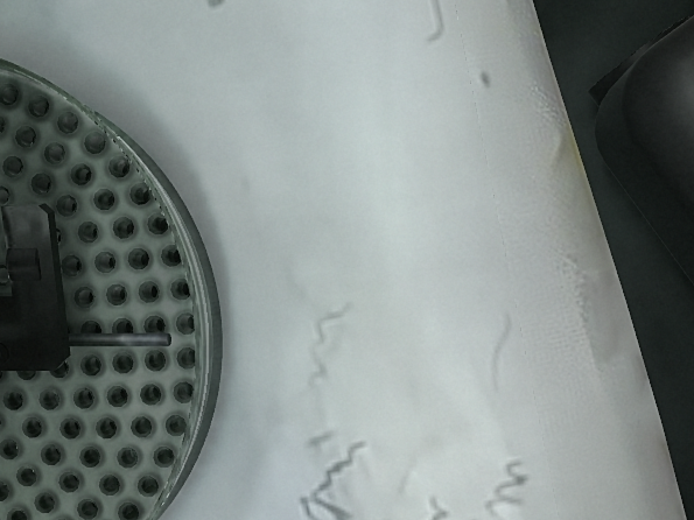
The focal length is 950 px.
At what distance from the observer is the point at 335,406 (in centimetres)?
19.3

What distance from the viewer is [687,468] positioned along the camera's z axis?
89.3 cm

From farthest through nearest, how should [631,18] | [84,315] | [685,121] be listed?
[631,18], [685,121], [84,315]

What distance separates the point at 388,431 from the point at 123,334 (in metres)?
0.057

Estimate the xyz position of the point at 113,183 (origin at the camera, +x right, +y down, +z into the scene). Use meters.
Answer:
(-0.046, -0.015, 0.186)

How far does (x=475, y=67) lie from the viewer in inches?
7.55

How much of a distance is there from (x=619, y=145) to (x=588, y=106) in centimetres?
17.7

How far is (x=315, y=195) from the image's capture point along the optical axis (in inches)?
7.63

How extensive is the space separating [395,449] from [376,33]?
0.084m

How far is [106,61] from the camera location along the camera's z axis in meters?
0.198

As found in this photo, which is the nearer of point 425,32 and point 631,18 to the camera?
point 425,32

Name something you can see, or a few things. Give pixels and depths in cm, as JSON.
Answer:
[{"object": "small bracket", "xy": [25, 318], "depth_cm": 17.0}]

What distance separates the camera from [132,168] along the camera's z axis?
186mm

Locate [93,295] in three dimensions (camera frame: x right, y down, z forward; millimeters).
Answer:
(-50, 7, 187)

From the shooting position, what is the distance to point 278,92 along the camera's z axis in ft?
0.640

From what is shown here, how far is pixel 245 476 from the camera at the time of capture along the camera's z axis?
0.636 ft

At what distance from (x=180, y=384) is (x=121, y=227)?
3.4 centimetres

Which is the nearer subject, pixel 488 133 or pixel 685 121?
pixel 488 133
